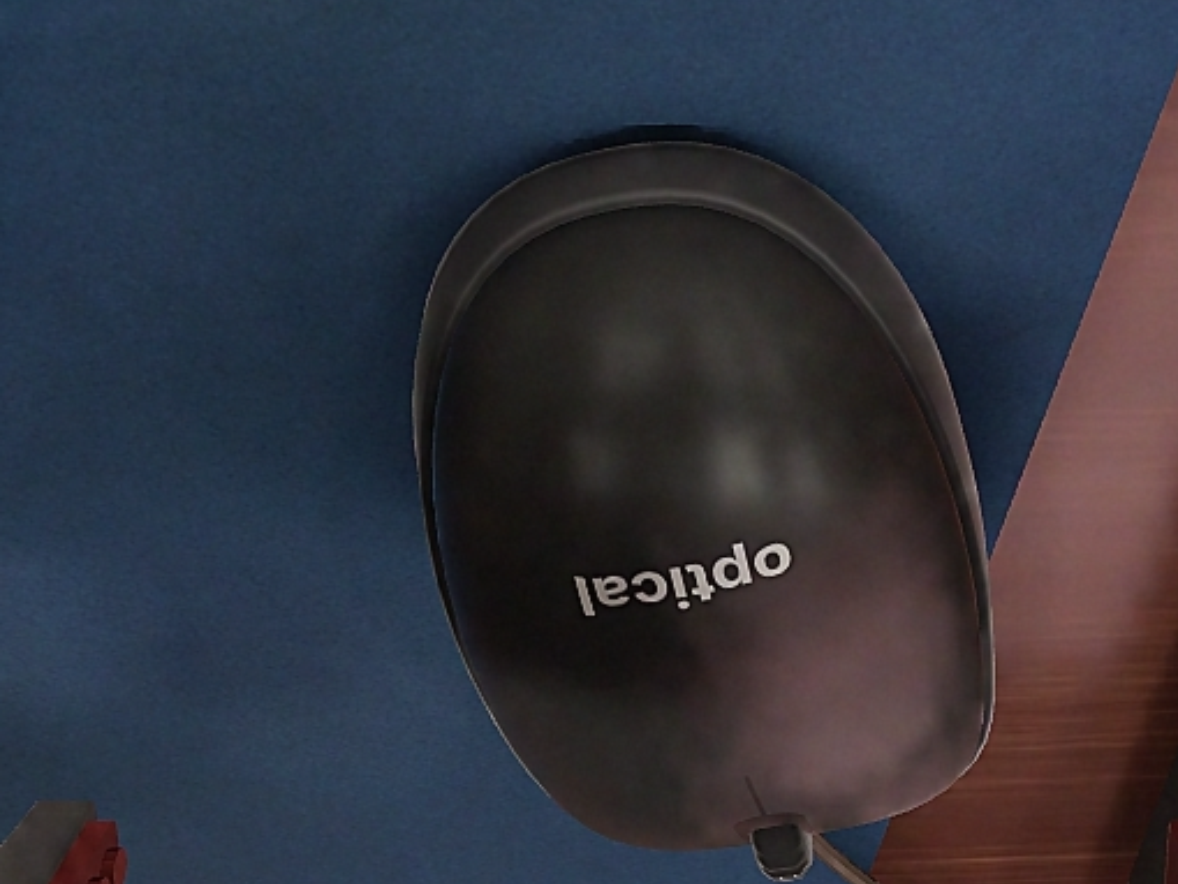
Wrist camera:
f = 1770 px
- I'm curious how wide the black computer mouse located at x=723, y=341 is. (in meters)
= 0.058
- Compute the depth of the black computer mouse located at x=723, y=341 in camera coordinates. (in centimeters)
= 17.0
